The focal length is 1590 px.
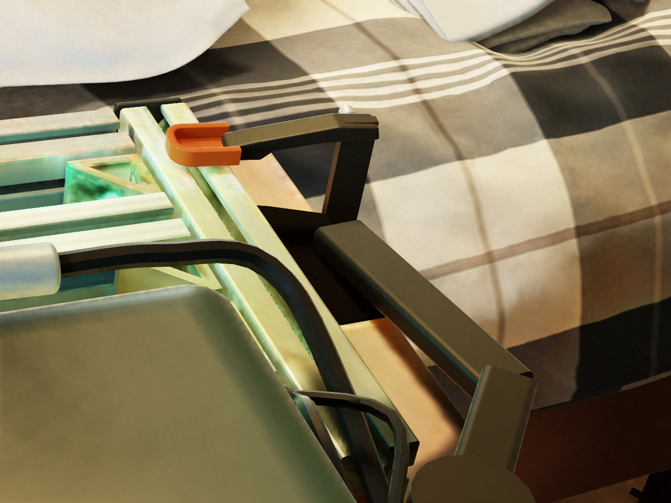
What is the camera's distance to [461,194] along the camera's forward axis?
1.11m

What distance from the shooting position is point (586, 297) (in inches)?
45.47

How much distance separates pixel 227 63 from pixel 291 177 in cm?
11.6

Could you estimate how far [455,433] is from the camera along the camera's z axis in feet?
2.44

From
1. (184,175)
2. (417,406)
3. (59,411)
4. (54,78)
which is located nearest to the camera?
(59,411)

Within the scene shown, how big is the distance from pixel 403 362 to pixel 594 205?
16.20 inches

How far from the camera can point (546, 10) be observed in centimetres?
126.6

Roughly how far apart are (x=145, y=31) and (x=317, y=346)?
1.455ft

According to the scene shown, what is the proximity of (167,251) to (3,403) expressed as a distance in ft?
0.53

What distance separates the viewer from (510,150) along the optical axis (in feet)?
3.73

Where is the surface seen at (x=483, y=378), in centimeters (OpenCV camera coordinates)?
(6.7, 5.7, 71.7)

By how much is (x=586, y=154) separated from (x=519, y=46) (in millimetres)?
125

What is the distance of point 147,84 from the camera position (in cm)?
108.6

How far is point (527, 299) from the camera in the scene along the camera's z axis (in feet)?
3.68

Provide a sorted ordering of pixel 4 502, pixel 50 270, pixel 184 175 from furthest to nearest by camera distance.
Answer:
pixel 184 175 > pixel 50 270 > pixel 4 502

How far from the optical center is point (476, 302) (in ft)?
3.61

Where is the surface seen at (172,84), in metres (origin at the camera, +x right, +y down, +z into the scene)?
(-0.111, -0.114, 1.088)

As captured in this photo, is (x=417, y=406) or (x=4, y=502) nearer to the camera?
(x=4, y=502)

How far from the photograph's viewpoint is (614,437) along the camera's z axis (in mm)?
1359

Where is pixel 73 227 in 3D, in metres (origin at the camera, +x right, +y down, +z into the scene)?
(-0.125, -0.012, 0.760)

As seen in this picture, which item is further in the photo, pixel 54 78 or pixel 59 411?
pixel 54 78

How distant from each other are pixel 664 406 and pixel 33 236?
2.486 ft

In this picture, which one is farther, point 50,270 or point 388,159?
point 388,159
